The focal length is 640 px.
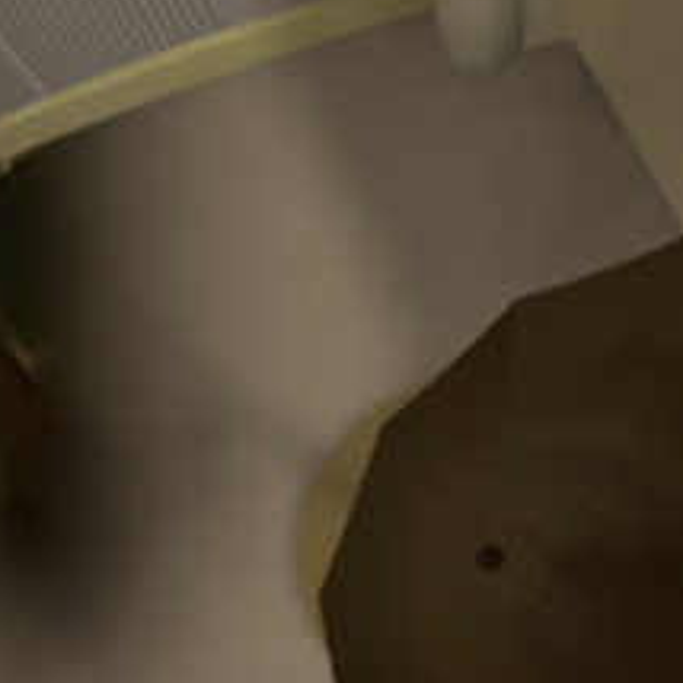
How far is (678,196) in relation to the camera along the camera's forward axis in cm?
37.0

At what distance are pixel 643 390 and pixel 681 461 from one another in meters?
0.011

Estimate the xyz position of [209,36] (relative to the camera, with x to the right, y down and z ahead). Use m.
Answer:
(-0.146, -0.298, 0.592)

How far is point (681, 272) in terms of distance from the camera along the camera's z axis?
0.69 inches

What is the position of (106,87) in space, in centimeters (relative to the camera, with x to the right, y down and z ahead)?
(-25.7, -24.6, 60.9)

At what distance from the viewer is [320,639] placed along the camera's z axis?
45.3 cm

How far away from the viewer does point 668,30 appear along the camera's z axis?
29.2 cm

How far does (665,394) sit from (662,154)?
1.346 ft

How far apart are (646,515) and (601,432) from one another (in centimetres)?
1.9

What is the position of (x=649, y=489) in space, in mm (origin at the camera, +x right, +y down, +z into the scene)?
(23, 13, 45)

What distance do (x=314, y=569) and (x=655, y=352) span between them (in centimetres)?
47.6

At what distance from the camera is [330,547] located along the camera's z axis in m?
0.468

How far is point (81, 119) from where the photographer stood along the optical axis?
64.5cm

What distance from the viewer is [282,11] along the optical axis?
58.2cm

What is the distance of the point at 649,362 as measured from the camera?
25mm

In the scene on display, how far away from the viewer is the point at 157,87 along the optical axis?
2.060 feet
